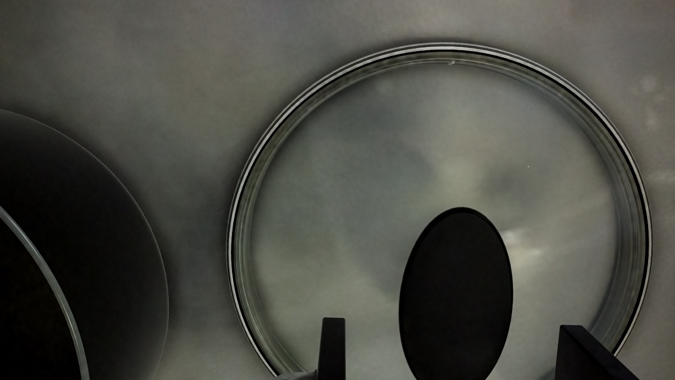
The estimated depth of the spot at pixel (160, 156) from the camera is 8.5 inches.
The spot at pixel (160, 129) sits 8.5 inches from the camera.
Of the pair the spot at pixel (17, 205) and the spot at pixel (126, 133), the one farther out is the spot at pixel (126, 133).
The picture puts the spot at pixel (143, 22) at a depth of 8.1 inches.
